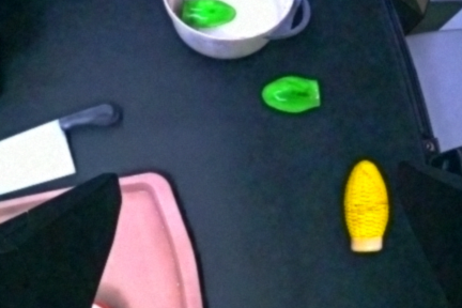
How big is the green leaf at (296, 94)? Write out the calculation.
True size ≈ 5.3 cm
Endpoints: (262, 94), (319, 94)
Size in the image = 319 − 262 = 57 px
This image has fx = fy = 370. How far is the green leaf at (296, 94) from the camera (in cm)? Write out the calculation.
Depth = focal length × true size ÷ size in the image = 370 × 5.3 ÷ 57 = 34.4 cm
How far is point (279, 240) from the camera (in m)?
0.307
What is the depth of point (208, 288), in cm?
29.1
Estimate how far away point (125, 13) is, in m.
0.355
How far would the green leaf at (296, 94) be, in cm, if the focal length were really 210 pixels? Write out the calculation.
Depth = focal length × true size ÷ size in the image = 210 × 5.3 ÷ 57 = 19.5 cm
